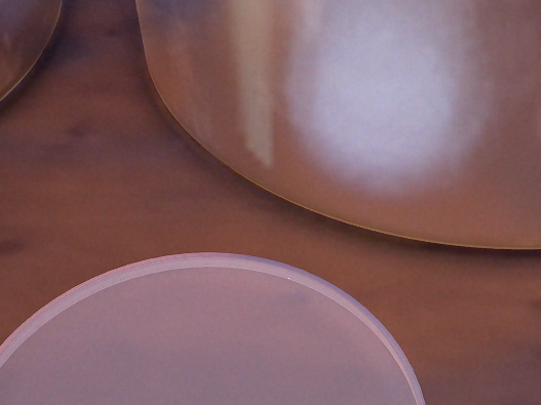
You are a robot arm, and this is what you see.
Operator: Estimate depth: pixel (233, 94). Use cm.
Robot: I'd say 32.3 cm.
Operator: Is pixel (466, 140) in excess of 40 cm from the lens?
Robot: nope
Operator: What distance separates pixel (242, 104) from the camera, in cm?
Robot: The camera is 32.3 cm from pixel (242, 104).
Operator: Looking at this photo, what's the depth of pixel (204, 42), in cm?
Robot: I'd estimate 31.9 cm.
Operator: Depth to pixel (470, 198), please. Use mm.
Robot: I'd say 302 mm.
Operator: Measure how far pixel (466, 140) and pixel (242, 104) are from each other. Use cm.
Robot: Close to 8.4 cm.
